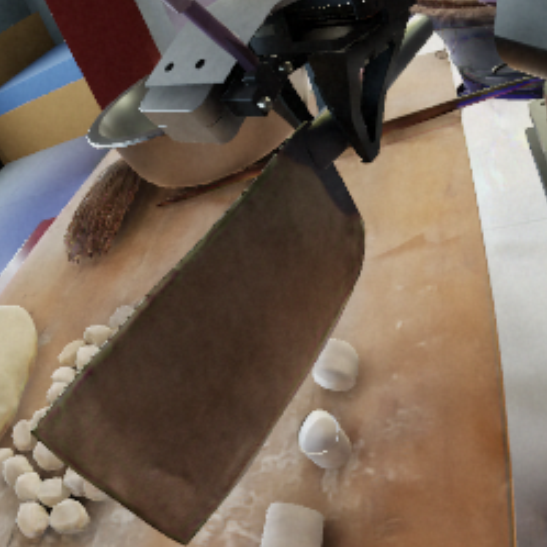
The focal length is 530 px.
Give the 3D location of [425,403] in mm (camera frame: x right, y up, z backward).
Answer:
(95, -85, -326)

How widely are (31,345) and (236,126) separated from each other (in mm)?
424

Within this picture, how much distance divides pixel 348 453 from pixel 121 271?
0.372 m

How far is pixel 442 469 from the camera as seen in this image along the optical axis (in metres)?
0.288

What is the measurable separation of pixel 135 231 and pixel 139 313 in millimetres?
481

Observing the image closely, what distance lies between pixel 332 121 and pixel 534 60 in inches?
5.89

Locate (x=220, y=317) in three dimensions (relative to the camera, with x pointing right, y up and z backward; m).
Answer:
(-0.023, -0.019, -0.229)

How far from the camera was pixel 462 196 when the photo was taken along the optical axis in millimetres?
457

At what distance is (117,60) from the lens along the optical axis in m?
1.568

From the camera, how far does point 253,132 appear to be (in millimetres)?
602

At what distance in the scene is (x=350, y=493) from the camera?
30.2 cm

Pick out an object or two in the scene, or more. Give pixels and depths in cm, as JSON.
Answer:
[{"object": "dark cleaver", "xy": [183, 407], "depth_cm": 21.9}, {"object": "brown straw whisk brush", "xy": [117, 181], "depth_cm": 69.8}]

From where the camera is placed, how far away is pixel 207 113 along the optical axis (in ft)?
0.632

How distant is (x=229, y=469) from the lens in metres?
0.246

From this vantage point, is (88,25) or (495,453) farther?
(88,25)

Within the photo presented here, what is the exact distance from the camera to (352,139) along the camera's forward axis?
0.864 ft

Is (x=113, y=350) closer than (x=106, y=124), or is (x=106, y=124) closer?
(x=113, y=350)

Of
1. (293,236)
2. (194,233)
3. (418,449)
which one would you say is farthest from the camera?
(194,233)
